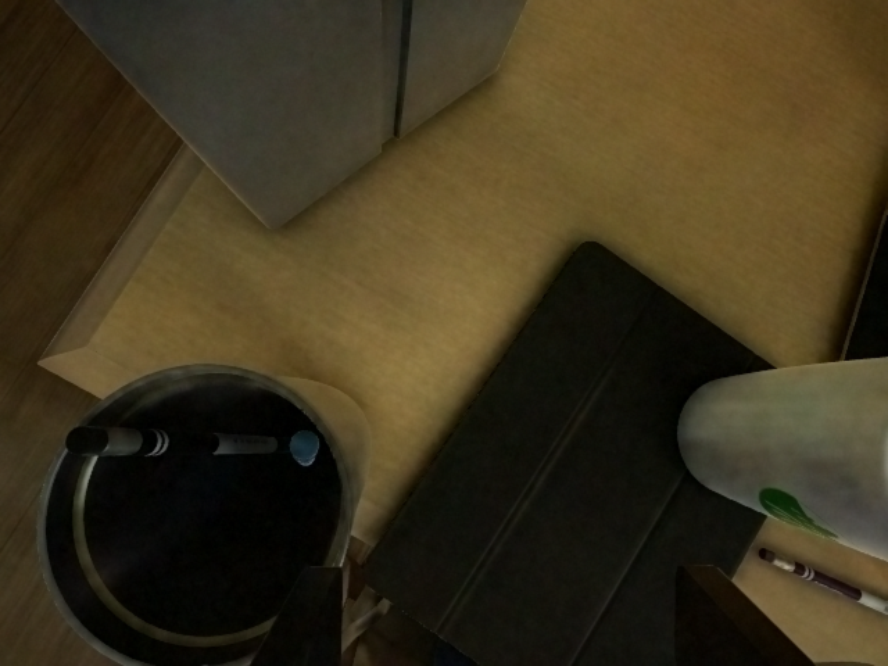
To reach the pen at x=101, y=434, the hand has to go left.
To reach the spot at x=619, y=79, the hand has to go right.
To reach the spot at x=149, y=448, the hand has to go left.
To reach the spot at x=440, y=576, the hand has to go left.
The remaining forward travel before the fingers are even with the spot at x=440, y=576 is 21 cm.
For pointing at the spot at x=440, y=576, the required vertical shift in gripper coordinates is down.
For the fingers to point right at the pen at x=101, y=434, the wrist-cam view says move up.
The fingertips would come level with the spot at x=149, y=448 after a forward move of 5 cm.
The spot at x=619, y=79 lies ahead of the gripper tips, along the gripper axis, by 26 cm.
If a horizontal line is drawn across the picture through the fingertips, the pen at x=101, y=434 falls above it.
